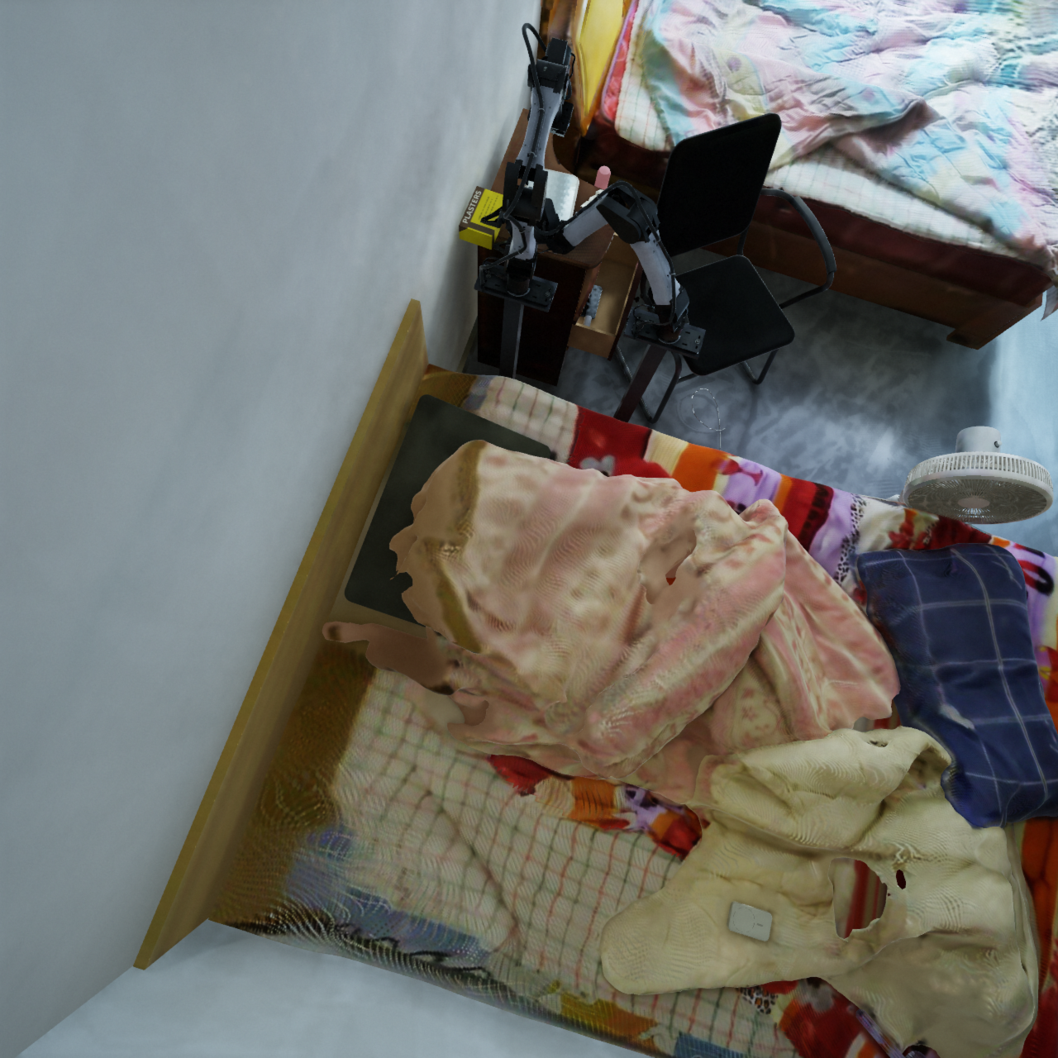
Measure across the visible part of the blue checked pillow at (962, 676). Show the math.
Physical size ≈ 72.0 cm
Edges: (935, 548), (994, 826)
Size in the image = √((994 − 935)² + (826 − 548)²) = 284 px
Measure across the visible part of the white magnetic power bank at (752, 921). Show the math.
Physical size ≈ 10.4 cm
Edges: (728, 914), (770, 927)
Size in the image = √((770 − 728)² + (927 − 914)²) = 44 px
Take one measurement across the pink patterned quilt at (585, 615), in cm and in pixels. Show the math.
Physical size ≈ 133.9 cm
Edges: (396, 567), (895, 695)
Size in the image = √((895 − 396)² + (695 − 567)²) = 515 px
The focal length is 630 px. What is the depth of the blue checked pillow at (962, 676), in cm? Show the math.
Depth = focal length × physical size ÷ size in the image = 630 × 72.0 ÷ 284 = 159.7 cm
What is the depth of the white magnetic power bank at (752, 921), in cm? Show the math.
Depth = focal length × physical size ÷ size in the image = 630 × 10.4 ÷ 44 = 148.9 cm
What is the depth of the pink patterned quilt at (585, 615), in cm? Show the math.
Depth = focal length × physical size ÷ size in the image = 630 × 133.9 ÷ 515 = 163.8 cm
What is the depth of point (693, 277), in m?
2.29
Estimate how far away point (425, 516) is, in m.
1.50
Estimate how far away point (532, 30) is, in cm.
142.6
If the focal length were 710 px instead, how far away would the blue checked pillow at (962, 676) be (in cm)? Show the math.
Depth = focal length × physical size ÷ size in the image = 710 × 72.0 ÷ 284 = 180.0 cm
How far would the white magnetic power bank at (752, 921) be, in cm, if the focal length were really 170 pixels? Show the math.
Depth = focal length × physical size ÷ size in the image = 170 × 10.4 ÷ 44 = 40.2 cm
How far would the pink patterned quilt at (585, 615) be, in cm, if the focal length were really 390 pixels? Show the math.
Depth = focal length × physical size ÷ size in the image = 390 × 133.9 ÷ 515 = 101.4 cm
